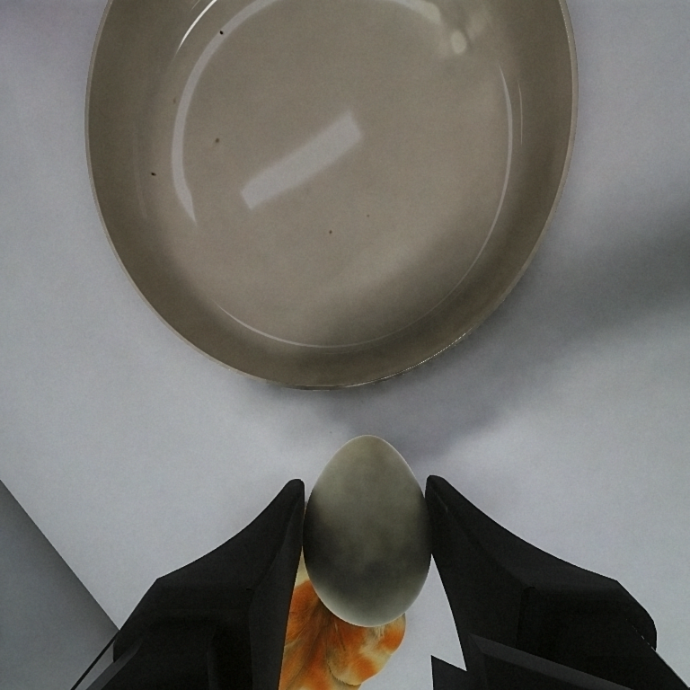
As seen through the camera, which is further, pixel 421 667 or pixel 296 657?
pixel 421 667

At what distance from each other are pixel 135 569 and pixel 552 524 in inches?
11.30

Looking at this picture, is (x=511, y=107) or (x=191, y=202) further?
(x=191, y=202)

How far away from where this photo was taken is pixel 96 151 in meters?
0.147

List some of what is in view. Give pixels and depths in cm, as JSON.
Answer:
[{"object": "egg", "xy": [367, 584], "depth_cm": 9.3}]

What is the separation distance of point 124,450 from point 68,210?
156 millimetres

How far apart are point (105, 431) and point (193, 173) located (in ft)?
0.584

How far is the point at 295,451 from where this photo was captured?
0.196m

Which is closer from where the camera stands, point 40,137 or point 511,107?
point 511,107

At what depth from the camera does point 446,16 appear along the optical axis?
5.45 inches

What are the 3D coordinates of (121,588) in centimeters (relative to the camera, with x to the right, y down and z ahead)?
(-17.0, 18.5, 23.9)

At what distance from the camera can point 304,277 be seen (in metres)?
0.171

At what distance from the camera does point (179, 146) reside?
167mm

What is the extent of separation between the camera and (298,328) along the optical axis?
17.6 centimetres

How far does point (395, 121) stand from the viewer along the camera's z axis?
5.91 inches

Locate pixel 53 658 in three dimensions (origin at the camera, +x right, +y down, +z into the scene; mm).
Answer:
(-198, 212, 213)

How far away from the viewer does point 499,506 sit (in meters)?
0.182

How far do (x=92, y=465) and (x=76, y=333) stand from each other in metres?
0.094
